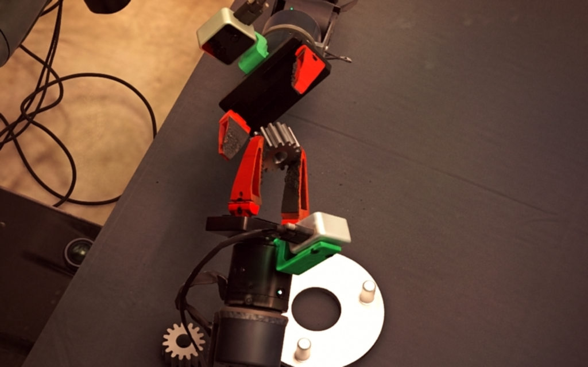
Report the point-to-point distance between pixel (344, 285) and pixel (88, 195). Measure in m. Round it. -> 1.2 m
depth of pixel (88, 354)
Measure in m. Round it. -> 1.7 m
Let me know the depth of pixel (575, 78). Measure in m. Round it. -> 1.9 m
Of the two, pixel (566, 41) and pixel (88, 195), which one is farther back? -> Pixel (88, 195)
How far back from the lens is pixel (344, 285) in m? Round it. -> 1.8 m
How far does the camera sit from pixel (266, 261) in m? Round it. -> 1.5 m
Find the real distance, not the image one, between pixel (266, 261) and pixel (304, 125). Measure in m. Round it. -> 0.4 m
